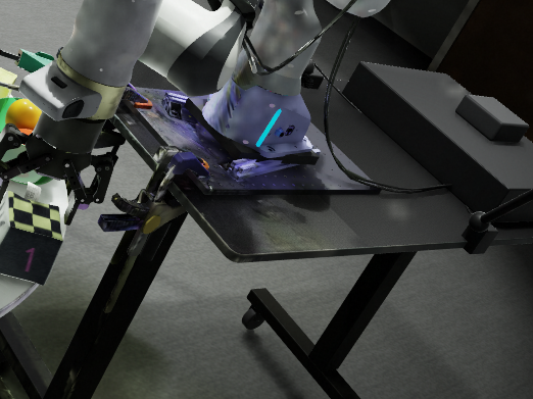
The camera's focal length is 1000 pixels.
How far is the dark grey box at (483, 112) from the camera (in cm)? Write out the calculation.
Actual size ≈ 16.4 cm
Edges: (463, 97), (519, 140)
Apparent size = √((519 - 463)² + (140 - 97)²) = 71 px
Depth = focal length × actual size / apparent size = 1000 × 16.4 / 71 = 231.0 cm
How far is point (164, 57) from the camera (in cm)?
118.3
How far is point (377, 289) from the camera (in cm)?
244.3
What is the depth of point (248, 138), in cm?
170.7
